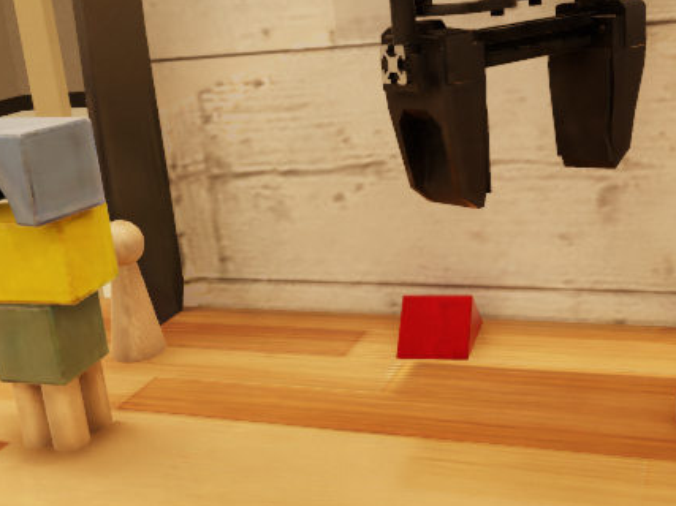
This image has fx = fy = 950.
distance from camera to the red block at (x=448, y=318): 387 millimeters
the spot at pixel (x=385, y=51) distance from lens: 256 millimeters
camera range to the bare wooden pawn at (x=138, y=321): 409 millimeters
distance from the red block at (x=448, y=318) to the bare wooden pawn at (x=138, y=321): 133 millimeters
farther-by the spot at pixel (x=140, y=351) vs the spot at pixel (x=656, y=407): 87 millimeters
the spot at pixel (x=675, y=415) ↔ the green block at (x=19, y=356) distance: 222 millimeters
lens-to-green block at (x=19, y=356) distance: 326 millimeters
